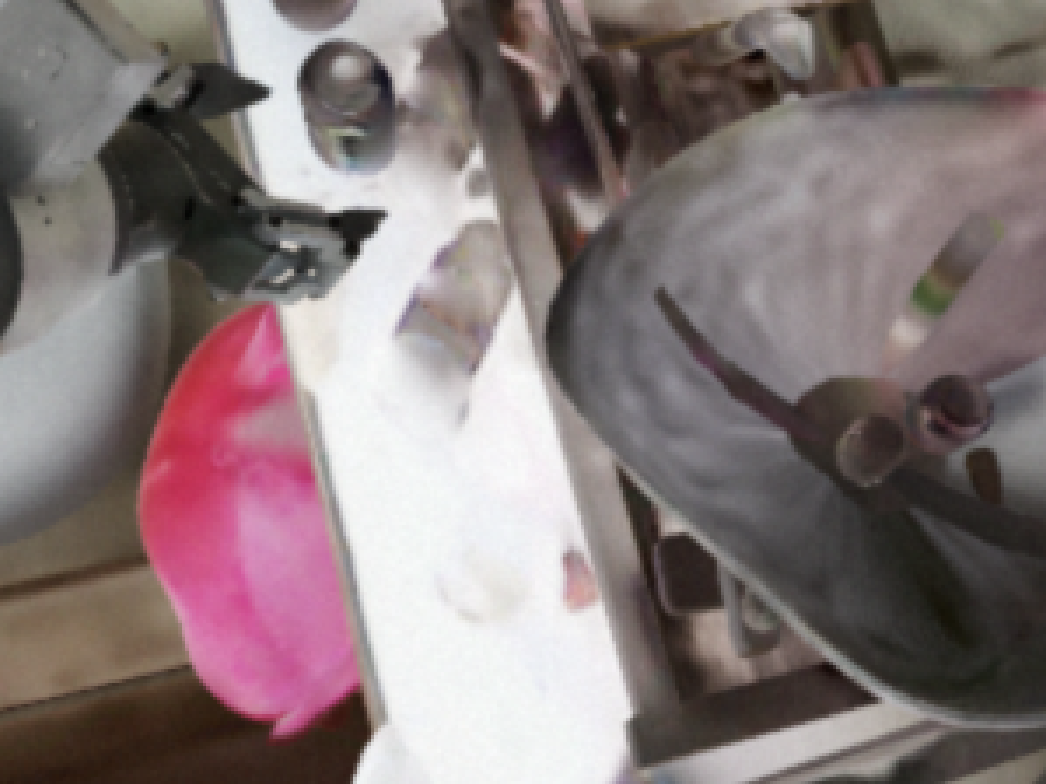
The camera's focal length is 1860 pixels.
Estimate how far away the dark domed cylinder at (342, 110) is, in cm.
93.0
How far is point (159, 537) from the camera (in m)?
1.279
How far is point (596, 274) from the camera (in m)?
0.736
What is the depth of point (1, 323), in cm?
55.2
